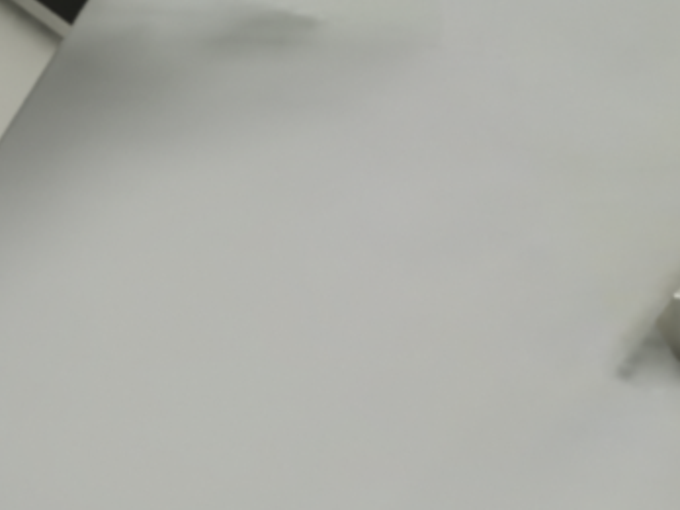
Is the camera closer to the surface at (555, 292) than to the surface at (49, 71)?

yes

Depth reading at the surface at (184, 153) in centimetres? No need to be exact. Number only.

51

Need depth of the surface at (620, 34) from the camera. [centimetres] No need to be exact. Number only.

52

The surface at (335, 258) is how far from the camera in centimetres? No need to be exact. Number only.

48

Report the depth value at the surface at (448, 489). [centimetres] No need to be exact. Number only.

42

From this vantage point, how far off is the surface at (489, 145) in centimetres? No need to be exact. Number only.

50

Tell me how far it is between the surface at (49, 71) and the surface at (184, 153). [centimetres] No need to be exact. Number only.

4

